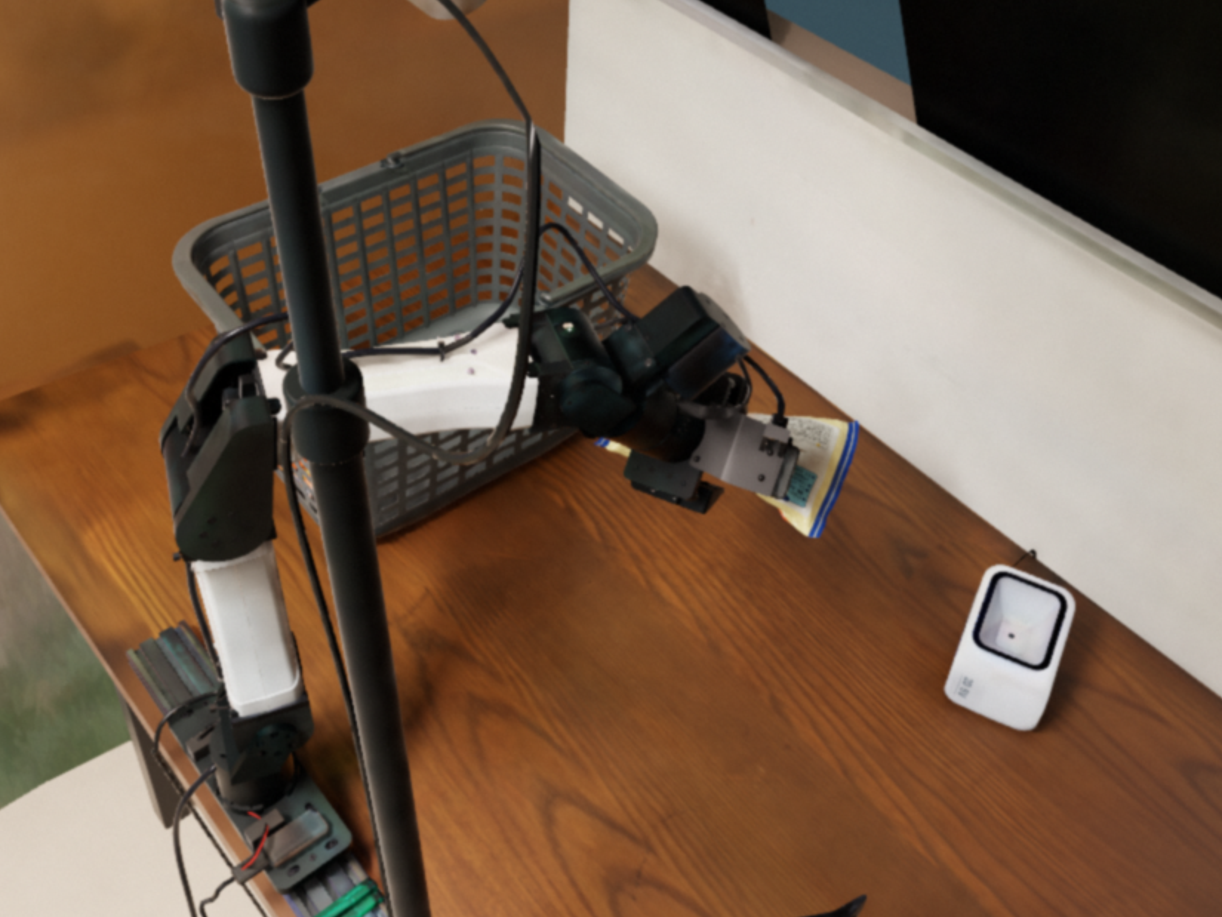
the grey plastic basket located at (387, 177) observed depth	1.4 m
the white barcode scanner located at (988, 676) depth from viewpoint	1.2 m
